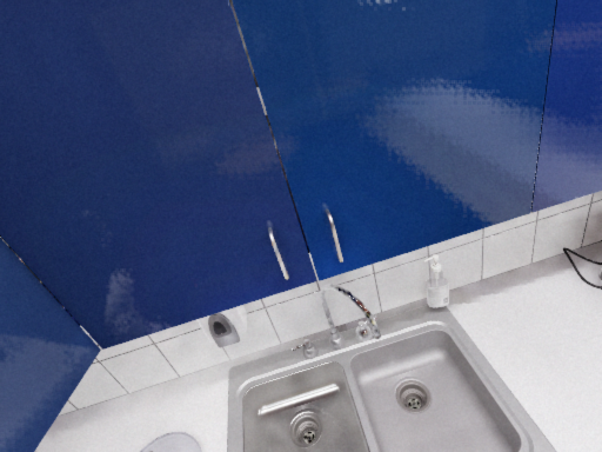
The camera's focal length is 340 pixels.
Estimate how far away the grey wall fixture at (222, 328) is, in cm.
103.4
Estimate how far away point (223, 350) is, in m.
1.259
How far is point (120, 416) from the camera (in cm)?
121.6
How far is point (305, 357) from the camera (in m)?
1.208
